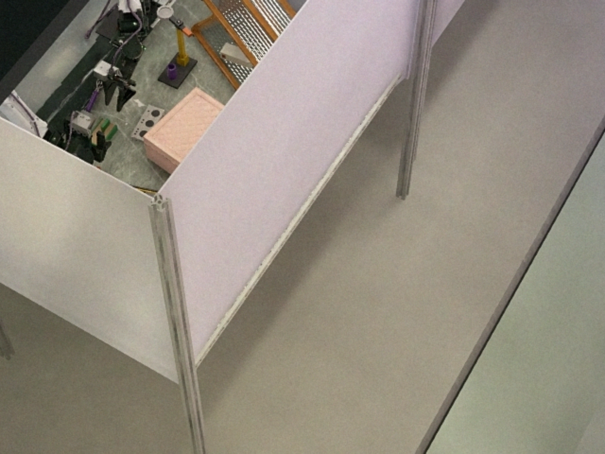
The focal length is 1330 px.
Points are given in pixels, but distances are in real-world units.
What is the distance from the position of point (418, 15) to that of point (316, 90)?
0.632 metres

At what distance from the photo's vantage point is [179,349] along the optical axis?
3269 millimetres

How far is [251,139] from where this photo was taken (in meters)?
3.121

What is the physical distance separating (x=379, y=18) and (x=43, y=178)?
1.107 m

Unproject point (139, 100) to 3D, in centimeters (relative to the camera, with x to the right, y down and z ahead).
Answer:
(-48.7, -37.7, 397.1)

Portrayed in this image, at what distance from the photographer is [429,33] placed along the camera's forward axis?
3935 millimetres

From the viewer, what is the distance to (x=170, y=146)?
12.331 feet

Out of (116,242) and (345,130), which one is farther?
(345,130)

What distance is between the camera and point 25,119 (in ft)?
11.705

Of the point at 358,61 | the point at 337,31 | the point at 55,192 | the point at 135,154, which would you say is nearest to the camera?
the point at 55,192

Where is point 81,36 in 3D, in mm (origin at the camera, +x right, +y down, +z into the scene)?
(-679, -586, 4088)

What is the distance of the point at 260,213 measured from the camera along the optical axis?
11.387ft

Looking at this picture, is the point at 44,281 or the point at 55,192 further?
the point at 44,281

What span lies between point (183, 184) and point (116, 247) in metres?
0.297

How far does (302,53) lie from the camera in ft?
10.337

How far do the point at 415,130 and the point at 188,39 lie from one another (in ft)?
2.672

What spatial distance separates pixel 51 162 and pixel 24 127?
74.7cm

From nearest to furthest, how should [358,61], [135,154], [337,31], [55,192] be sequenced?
[55,192] → [337,31] → [358,61] → [135,154]

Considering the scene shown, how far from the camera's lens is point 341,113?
12.205 feet

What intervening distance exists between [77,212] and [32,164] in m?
0.157

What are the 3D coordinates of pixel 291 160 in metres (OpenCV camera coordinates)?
(-0.029, -0.175, 3.496)

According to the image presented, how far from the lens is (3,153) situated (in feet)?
9.796

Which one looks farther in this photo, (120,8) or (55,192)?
(120,8)
